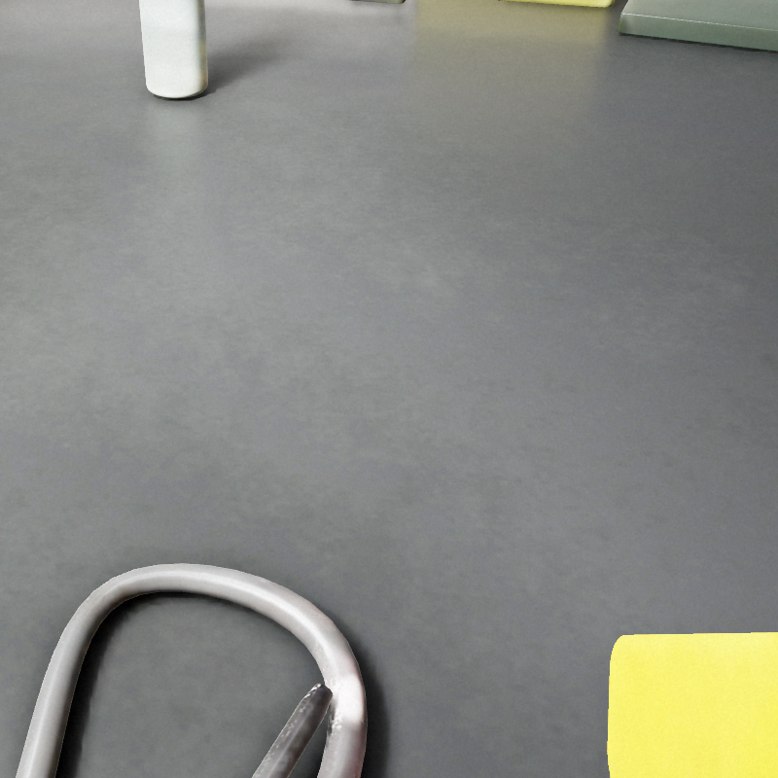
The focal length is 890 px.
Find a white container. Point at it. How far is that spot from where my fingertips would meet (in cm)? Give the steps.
Where the fingertips would meet: pixel (276, 701), depth ≈ 8.3 cm
White container: pixel (187, 74), depth ≈ 30.6 cm
Forward = object depth - fingertip depth = 30.6 - 8.3 = 22.3 cm
Right of the fingertips ≈ -2.8 cm
Down from the fingertips ≈ -13.7 cm
Distance = sqrt(forward^2 + right^2 + down^2) = sqrt(22.3^2 + (-2.8)^2 + (-13.7)^2) = 26.3 cm
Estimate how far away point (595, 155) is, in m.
0.281
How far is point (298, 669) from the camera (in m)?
0.141
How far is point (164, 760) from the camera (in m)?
0.130
